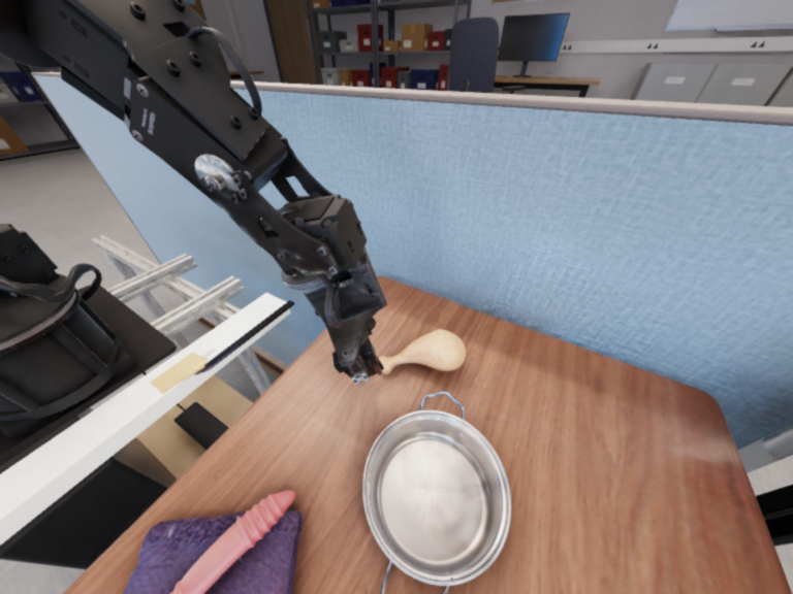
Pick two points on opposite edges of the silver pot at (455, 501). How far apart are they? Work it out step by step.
True size ≈ 9.8 cm
Edge pixels: (364, 507), (507, 480)
Size in the image = √((507 - 364)² + (507 - 480)²) = 146 px
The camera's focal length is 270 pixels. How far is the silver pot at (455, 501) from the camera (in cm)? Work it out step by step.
Depth = focal length × true size / size in the image = 270 × 9.8 / 146 = 18.1 cm
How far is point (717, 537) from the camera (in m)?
0.186
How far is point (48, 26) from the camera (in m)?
0.093
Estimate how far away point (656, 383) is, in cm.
27.5
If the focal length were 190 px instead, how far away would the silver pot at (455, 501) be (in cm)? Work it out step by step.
Depth = focal length × true size / size in the image = 190 × 9.8 / 146 = 12.8 cm
